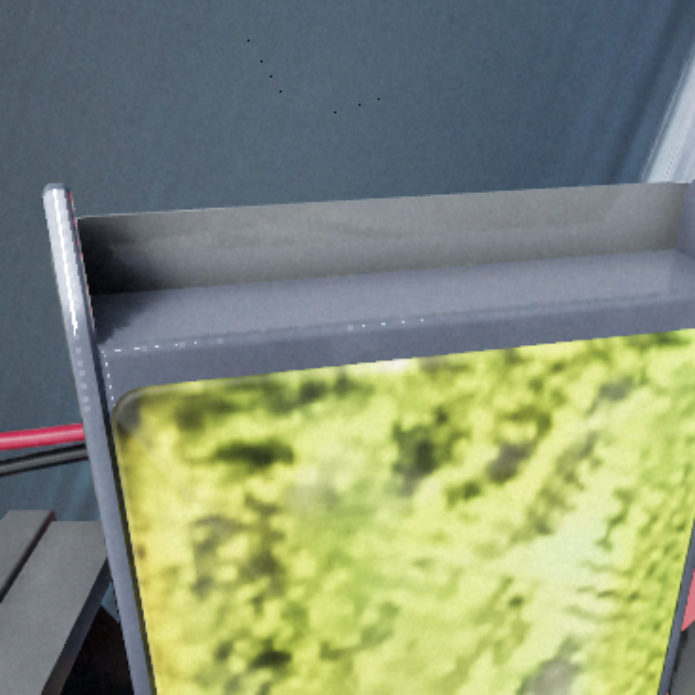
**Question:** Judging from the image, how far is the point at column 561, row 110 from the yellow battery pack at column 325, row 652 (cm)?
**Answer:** approximately 20.6 cm

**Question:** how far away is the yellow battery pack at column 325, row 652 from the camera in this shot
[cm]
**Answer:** approximately 6.9 cm

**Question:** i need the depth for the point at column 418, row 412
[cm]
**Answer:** approximately 6.1 cm

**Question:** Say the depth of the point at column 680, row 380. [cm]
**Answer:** approximately 6.6 cm

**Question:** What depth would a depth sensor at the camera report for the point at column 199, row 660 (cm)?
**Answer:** approximately 6.6 cm

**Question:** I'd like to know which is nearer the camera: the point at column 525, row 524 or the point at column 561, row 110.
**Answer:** the point at column 525, row 524

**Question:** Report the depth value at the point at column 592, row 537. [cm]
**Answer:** approximately 7.1 cm

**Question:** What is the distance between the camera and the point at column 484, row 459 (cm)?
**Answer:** approximately 6.5 cm

